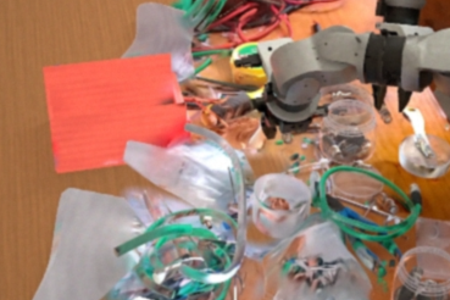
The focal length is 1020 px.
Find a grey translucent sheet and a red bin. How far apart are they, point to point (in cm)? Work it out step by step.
Grey translucent sheet: at (92, 215), depth ≈ 119.0 cm
Red bin: at (134, 94), depth ≈ 136.8 cm
Offset across the image ≈ 14.3 cm
Depth offset = 136.8 - 119.0 = 17.8 cm
Total distance = sqrt(offset across the image^2 + depth offset^2) = sqrt(14.3^2 + 17.8^2) = 22.8 cm
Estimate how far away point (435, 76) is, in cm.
112.7
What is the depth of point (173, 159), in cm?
127.1
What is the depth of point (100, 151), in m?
1.268
